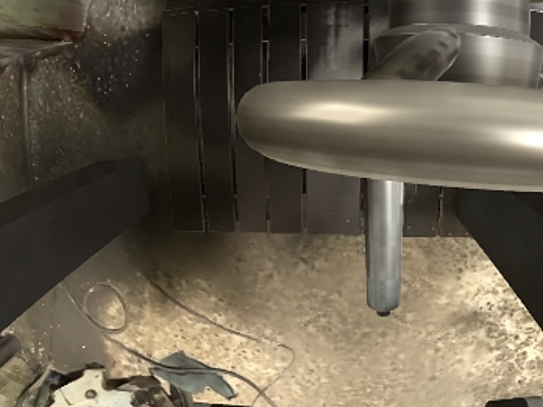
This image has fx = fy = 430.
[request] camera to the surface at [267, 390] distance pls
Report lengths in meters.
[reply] 1.209 m.
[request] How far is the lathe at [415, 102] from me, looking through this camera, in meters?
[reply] 0.062 m.
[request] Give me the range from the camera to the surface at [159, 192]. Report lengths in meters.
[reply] 1.084 m.
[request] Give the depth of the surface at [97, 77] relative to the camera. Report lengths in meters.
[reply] 1.027 m.
